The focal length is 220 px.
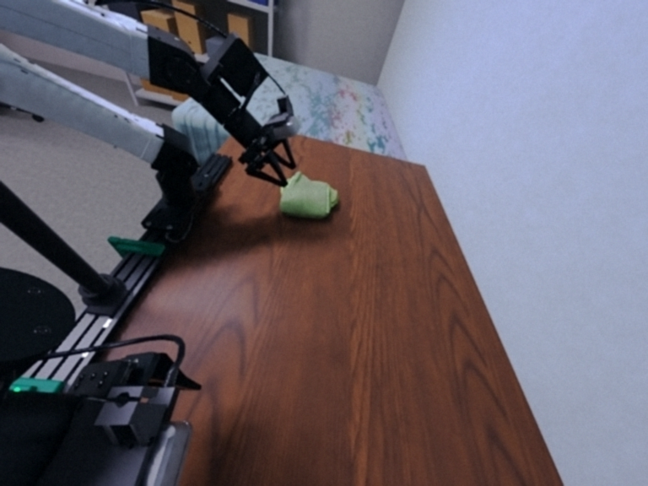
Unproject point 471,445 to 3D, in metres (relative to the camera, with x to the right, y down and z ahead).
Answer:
(0.238, 0.327, 0.352)

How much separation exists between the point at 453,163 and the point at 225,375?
2.965 feet

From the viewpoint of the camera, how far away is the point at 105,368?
0.178 m

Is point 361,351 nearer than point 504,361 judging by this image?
Yes

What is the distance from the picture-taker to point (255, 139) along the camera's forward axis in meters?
0.401

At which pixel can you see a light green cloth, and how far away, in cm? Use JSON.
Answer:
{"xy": [299, 189], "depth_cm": 62.2}

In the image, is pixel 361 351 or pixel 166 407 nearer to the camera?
pixel 166 407

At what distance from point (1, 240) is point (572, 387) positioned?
2.195 meters

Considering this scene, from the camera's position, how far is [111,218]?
1317 millimetres

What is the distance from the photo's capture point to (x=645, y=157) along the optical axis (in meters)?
0.328

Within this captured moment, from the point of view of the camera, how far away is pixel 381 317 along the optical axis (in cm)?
46.1

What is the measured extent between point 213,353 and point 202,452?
0.121 m

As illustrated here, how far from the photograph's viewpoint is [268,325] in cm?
40.4

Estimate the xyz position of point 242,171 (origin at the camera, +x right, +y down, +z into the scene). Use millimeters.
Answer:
(-252, -220, 673)

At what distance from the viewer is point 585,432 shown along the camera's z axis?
33.4 centimetres

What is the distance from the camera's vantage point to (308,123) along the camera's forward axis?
1.086 meters

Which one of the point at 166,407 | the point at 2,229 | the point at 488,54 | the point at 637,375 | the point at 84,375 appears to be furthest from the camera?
the point at 2,229

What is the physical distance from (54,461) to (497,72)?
3.531 feet
